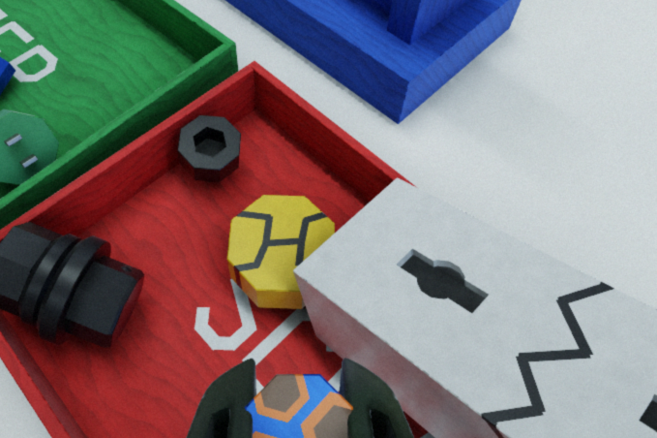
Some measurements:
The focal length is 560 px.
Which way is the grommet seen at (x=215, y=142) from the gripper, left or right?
Left, I think.

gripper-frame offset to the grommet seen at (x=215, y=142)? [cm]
The fingertips will meet the grommet seen at (x=215, y=142) after a gripper-frame move of 3.2cm to the left, 2.9cm down and 15.1cm forward.

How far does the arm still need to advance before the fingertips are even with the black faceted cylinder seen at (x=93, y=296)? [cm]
Estimated 7.6cm.

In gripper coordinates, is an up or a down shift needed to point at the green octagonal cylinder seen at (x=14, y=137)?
To aim directly at the green octagonal cylinder seen at (x=14, y=137), the end effector must shift, in its own frame, down.

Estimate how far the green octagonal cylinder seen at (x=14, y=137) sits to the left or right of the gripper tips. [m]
For the green octagonal cylinder seen at (x=14, y=137): 0.105m to the left.

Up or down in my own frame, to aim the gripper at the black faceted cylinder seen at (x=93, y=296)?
For pointing at the black faceted cylinder seen at (x=93, y=296), the required vertical shift in the gripper's own frame is down.

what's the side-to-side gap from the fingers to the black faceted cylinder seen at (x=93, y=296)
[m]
That's 0.065m to the left.

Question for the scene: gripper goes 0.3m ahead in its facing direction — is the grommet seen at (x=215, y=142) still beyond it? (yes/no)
no

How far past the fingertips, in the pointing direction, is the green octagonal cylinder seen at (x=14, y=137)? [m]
0.129m ahead.

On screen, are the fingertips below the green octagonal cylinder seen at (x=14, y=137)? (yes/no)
Yes.

